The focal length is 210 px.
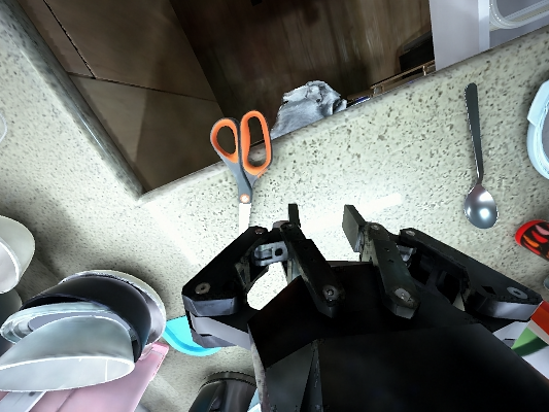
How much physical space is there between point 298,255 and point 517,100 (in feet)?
1.101

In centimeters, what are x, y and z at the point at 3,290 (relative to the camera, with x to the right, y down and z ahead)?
(-37.6, 12.0, 31.2)

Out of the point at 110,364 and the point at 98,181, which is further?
the point at 110,364

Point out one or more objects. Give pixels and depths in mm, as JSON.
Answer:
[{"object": "pale bowl", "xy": [56, 345], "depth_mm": 256}, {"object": "orange-handled scissors", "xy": [247, 172], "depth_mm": 269}, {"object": "spoon", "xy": [483, 218], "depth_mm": 274}]

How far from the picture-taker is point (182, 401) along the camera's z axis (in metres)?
0.524

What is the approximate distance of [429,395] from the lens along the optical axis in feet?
0.105

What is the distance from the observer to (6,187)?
31.7 centimetres

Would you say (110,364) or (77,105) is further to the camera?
(110,364)

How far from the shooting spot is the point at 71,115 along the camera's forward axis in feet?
0.892

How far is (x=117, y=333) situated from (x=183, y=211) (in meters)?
0.192

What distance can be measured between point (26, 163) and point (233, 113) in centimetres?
86.6

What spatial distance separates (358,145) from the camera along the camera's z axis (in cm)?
25.9

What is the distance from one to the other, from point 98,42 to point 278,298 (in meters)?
0.542

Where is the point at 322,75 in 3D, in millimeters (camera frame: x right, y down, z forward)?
(232, -604, 961)

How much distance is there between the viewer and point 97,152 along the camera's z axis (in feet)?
0.945

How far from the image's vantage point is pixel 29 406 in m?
0.303

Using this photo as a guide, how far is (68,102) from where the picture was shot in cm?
26.9

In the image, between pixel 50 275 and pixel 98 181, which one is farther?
pixel 50 275
